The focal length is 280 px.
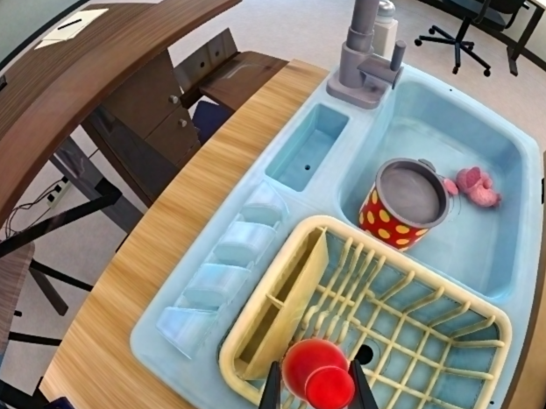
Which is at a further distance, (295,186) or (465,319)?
(295,186)

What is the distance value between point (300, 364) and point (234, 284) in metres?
0.067

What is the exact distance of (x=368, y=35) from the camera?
0.194 metres

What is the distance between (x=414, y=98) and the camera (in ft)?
0.944

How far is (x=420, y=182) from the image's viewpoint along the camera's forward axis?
214mm

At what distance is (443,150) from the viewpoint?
0.291 m

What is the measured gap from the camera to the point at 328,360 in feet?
0.351

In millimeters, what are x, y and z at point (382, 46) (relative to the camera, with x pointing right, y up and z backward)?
(100, 150, -222)

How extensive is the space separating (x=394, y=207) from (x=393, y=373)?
0.137 metres

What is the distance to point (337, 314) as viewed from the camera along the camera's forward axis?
191 mm

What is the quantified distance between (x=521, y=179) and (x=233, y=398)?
33.2 centimetres

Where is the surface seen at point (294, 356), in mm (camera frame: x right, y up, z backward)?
(9, -72, -119)

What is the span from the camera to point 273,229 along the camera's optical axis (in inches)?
7.07

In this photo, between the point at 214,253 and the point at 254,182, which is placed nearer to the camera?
the point at 214,253

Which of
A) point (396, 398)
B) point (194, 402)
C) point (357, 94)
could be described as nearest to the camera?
point (194, 402)

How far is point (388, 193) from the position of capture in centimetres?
20.7

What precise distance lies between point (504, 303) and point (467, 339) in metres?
0.051
